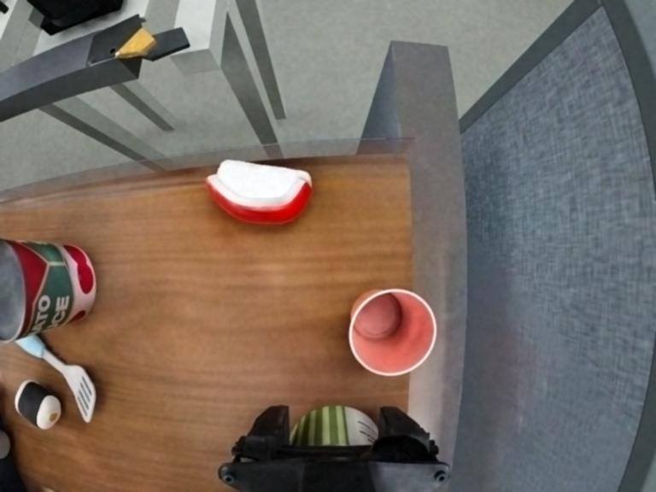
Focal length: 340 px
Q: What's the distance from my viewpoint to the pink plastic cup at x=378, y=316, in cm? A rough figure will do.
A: 21 cm.
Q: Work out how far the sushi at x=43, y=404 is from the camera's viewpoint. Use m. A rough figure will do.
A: 0.18 m.
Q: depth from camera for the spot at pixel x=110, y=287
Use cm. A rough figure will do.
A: 21 cm.
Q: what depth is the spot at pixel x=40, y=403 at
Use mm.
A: 176 mm.
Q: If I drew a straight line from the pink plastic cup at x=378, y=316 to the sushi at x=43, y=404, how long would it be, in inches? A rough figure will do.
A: 10 in.
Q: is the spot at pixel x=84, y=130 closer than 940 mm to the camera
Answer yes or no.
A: Yes.
